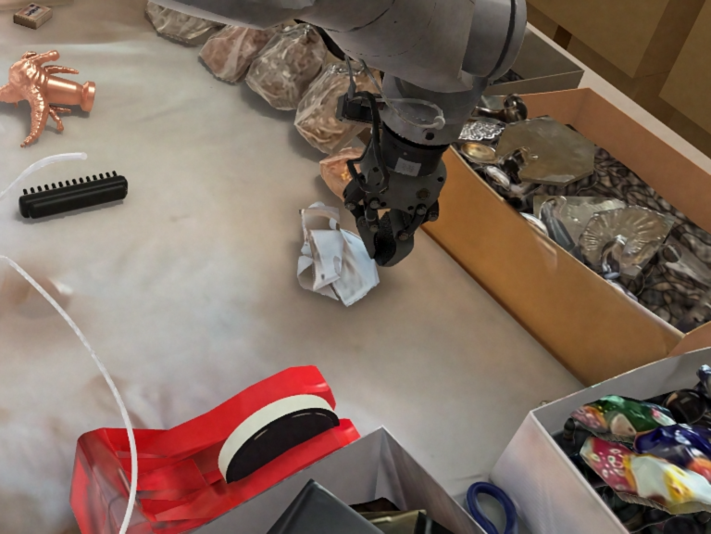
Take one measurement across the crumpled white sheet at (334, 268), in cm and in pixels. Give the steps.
Physical size ≈ 10.8 cm
Opposite edges: (299, 210), (355, 301)
Size in pixels = √((355 - 299)² + (301 - 210)²) = 107 px
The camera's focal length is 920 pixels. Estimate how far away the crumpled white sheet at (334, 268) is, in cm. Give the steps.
Depth = focal length · physical size / size in pixels = 920 · 10.8 / 107 = 92.9 cm
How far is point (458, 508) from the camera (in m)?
0.603
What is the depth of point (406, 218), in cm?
84.9
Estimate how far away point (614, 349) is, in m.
0.814
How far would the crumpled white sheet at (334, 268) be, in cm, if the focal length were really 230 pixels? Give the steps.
Depth = focal length · physical size / size in pixels = 230 · 10.8 / 107 = 23.2 cm
